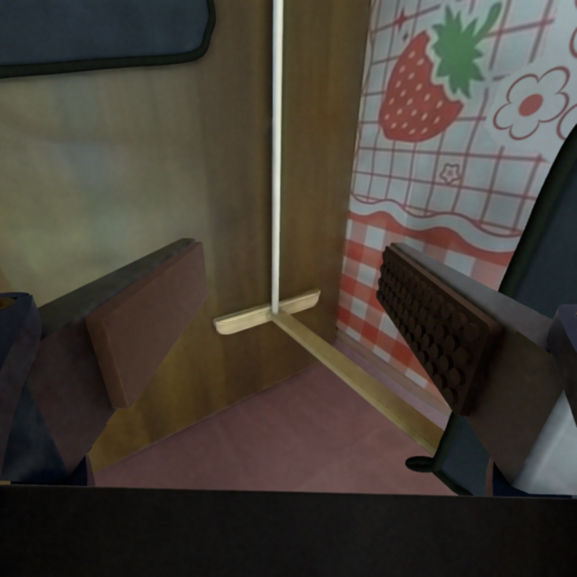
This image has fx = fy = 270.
Prompt: What depth would a depth sensor at the camera report for the point at (200, 452) in centimeters? Return JSON.
Response: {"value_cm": 47.0}

Prompt: depth of the point at (333, 101)
Answer in centimeters. Return JSON.
Response: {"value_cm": 42.9}

Prompt: From this vantage point, how far off is the point at (181, 321) in centimeters? Return JSON.
Response: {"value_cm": 7.5}

